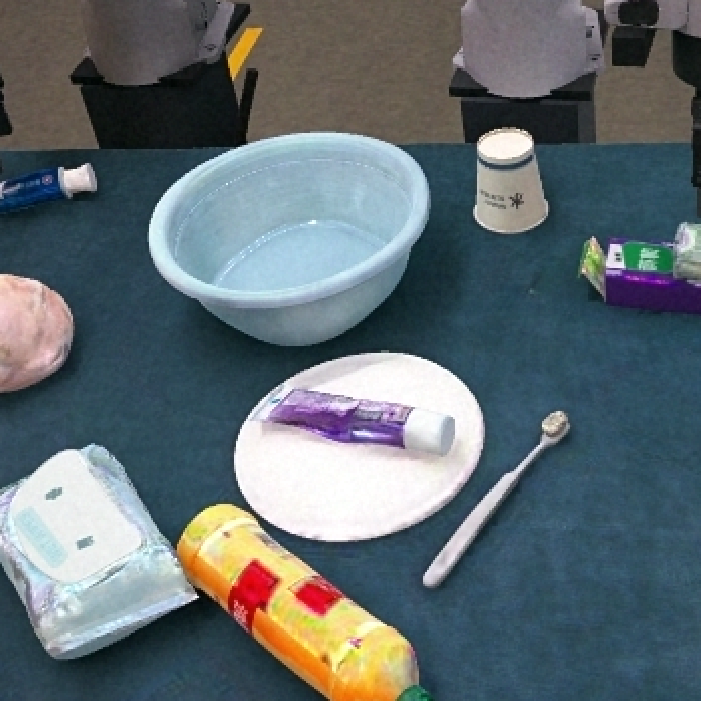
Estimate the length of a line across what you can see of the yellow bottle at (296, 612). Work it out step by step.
Actual size ≈ 5.8 cm
Edges: (268, 648), (324, 578)
Size in pixels = √((324 - 268)² + (648 - 578)²) = 90 px
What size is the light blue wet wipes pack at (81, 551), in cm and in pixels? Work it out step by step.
Actual size ≈ 14.5 cm
Edges: (35, 471), (130, 634)
Size in pixels = √((130 - 35)² + (634 - 471)²) = 189 px
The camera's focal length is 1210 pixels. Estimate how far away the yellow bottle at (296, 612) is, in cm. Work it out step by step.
Distance = focal length · actual size / size in pixels = 1210 · 5.8 / 90 = 78.0 cm
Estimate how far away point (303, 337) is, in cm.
108.6
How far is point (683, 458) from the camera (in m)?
0.965
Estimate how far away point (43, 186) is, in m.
1.309
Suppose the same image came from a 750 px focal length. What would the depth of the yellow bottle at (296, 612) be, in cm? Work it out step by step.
Distance = focal length · actual size / size in pixels = 750 · 5.8 / 90 = 48.3 cm
